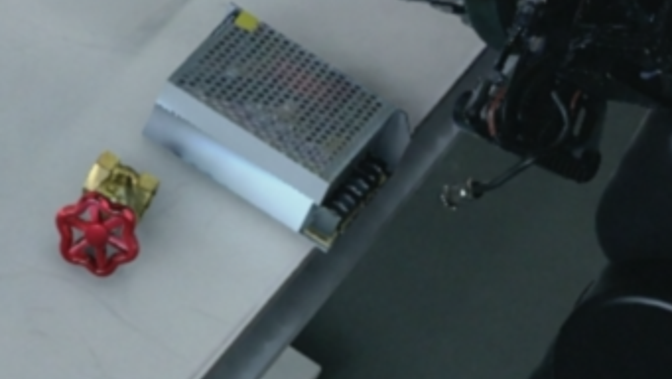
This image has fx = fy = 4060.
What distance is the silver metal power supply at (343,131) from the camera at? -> Maybe 2.23 meters.
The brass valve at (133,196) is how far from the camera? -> Roughly 2.15 meters from the viewpoint.
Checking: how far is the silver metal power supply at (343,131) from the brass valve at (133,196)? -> Approximately 0.14 meters.
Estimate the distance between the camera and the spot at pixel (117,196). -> Approximately 2.14 meters.
